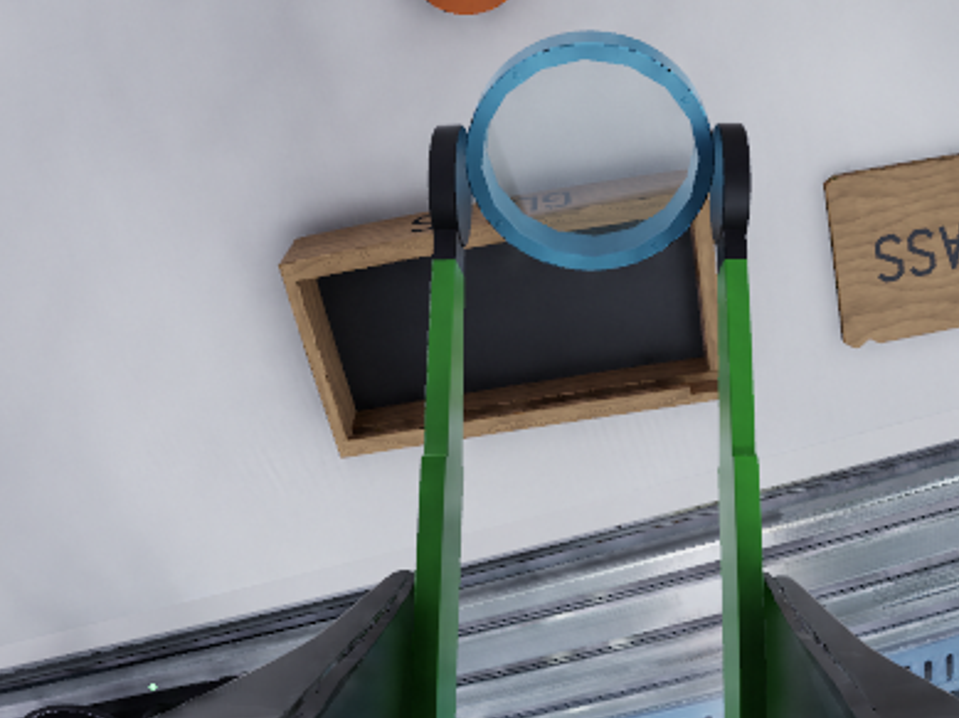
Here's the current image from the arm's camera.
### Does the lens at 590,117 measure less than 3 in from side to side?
yes

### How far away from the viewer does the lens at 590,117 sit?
5.7 in

